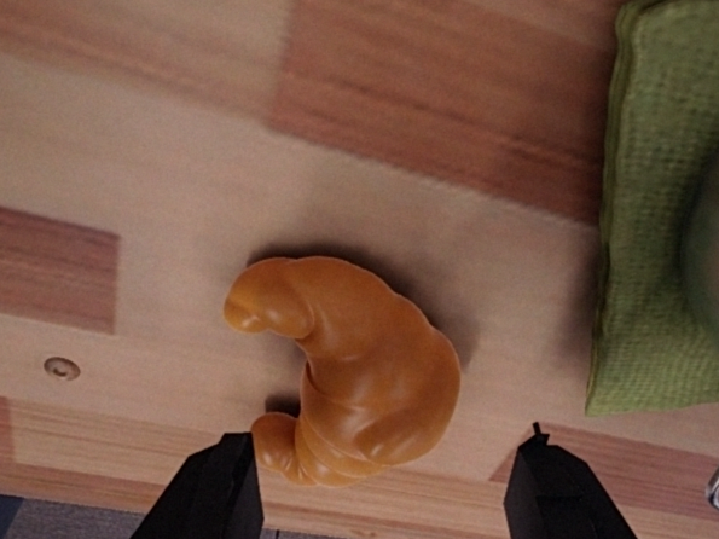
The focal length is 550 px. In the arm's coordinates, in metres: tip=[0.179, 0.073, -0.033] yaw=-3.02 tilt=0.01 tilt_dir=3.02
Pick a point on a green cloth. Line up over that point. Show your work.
Green cloth: pixel (683, 121)
Where the gripper would land: (385, 438)
Offset right in the picture ≈ 0.046 m
Offset up in the picture ≈ 0.060 m
Picture right, in the arm's axes = (cos(yaw), sin(yaw)) = (cos(-3.02), sin(-3.02)) = (-0.993, -0.121)
Picture up, in the arm's axes = (-sin(yaw), cos(yaw)) = (0.121, -0.993)
Move = offset right * picture right + offset up * picture up = 0.046 * (-0.993, -0.121) + 0.060 * (0.121, -0.993) = (-0.038, -0.065) m
New position = tip + move = (0.179, 0.073) + (-0.038, -0.065) = (0.141, 0.008) m
Length of the move = sqrt((-0.038)^2 + (-0.065)^2) = 0.075 m
Lined up already (within 0.02 m)? 0.075 >= 0.02, so no
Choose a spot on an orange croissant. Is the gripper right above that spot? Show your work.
Orange croissant: pixel (361, 358)
Where the gripper would land: (385, 438)
Offset right in the picture ≈ -0.004 m
Offset up in the picture ≈ 0.015 m
Picture right, in the arm's axes = (cos(yaw), sin(yaw)) = (cos(-3.02), sin(-3.02)) = (-0.993, -0.121)
Picture up, in the arm's axes = (-sin(yaw), cos(yaw)) = (0.121, -0.993)
Move = offset right * picture right + offset up * picture up = -0.004 * (-0.993, -0.121) + 0.015 * (0.121, -0.993) = (0.006, -0.014) m
New position = tip + move = (0.179, 0.073) + (0.006, -0.014) = (0.185, 0.059) m
Length of the move = sqrt(0.006^2 + (-0.014)^2) = 0.015 m
Lined up (within 0.02 m)? 0.015 < 0.02, so yes
